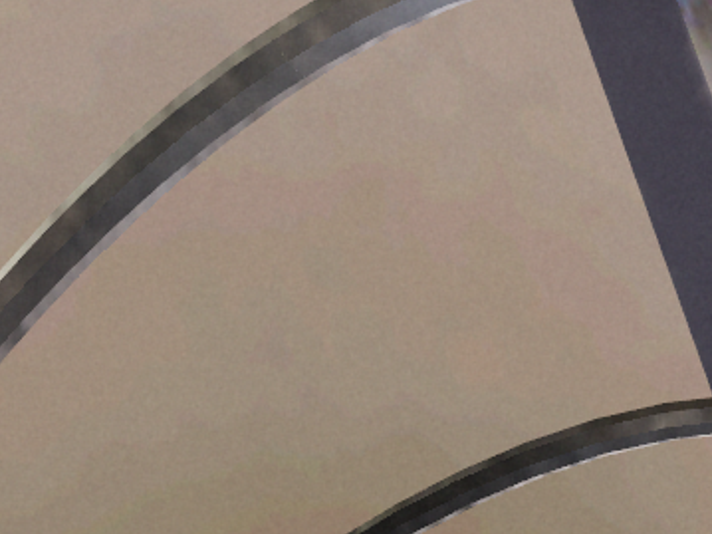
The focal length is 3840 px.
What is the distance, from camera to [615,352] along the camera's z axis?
3.616 ft

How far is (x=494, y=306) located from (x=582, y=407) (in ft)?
0.124

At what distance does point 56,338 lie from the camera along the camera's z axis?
101.4 centimetres

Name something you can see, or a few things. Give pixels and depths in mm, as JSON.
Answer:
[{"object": "thick cable", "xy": [363, 4], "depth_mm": 608}]

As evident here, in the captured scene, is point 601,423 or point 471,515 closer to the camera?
point 601,423

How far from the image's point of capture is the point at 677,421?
57.4 cm

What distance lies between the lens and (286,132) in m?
1.081

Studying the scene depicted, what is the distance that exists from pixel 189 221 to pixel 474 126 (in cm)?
10.6

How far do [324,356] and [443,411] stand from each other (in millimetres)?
38

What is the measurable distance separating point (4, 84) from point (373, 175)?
0.113 meters

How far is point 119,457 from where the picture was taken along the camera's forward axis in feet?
3.304

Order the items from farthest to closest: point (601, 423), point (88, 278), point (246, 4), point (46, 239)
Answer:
point (246, 4), point (88, 278), point (46, 239), point (601, 423)

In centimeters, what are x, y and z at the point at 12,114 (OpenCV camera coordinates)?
(-9.3, -4.1, 103.9)

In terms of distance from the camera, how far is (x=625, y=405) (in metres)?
1.095

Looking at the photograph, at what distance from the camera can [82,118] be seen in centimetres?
105.0

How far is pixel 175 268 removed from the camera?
1.042 metres

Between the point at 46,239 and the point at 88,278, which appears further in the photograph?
the point at 88,278

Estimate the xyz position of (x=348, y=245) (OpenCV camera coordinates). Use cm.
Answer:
(-0.2, -0.6, 107.3)
